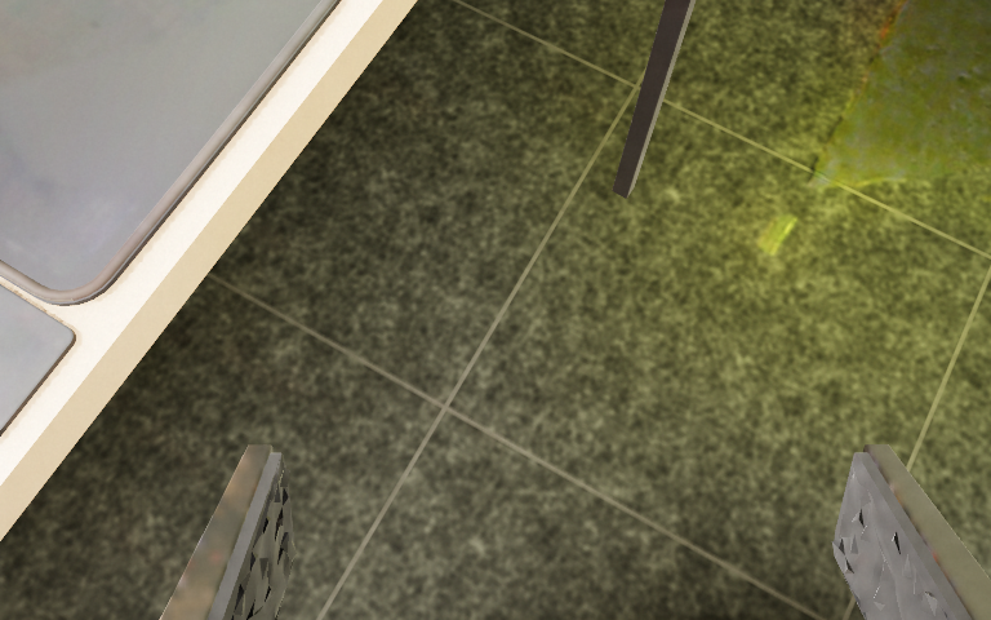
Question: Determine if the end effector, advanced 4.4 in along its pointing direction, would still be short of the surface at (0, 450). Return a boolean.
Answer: false

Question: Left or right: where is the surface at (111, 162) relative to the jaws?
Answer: left

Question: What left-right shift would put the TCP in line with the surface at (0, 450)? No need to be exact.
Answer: 5 in left

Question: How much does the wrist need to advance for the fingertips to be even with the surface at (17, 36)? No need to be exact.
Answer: 5 in

